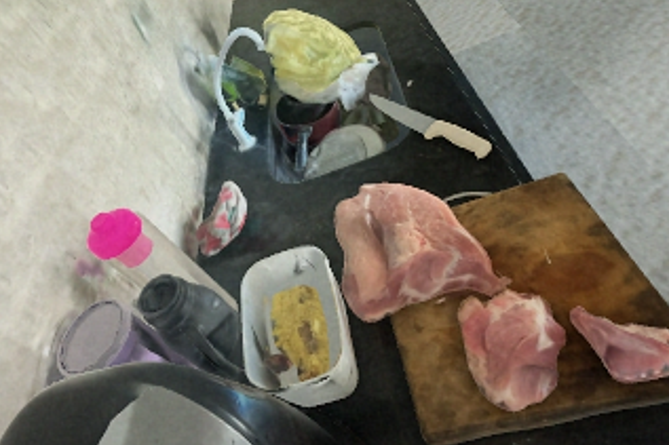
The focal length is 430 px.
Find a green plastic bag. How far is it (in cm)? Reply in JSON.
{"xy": [241, 83], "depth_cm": 113.8}
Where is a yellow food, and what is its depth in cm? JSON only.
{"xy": [296, 340], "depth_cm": 57.2}
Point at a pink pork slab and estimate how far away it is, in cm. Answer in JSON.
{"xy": [501, 336], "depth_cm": 49.5}
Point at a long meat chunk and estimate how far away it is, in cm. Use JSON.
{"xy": [653, 344], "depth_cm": 42.1}
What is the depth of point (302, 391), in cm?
51.7
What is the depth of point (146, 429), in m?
0.310
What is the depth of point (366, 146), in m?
1.028
